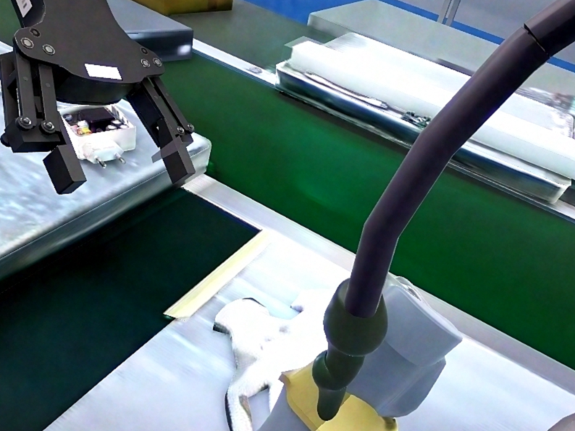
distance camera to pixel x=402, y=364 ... 18.2 centimeters.
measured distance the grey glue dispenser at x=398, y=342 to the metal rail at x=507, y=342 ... 35.4 centimeters.
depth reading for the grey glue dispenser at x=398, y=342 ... 16.5 centimeters.
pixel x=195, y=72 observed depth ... 82.8 centimeters.
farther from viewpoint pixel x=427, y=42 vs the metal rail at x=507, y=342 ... Pixel x=427, y=42.
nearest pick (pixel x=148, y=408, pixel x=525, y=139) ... Pixel x=148, y=408.
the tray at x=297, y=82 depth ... 79.9 centimeters.
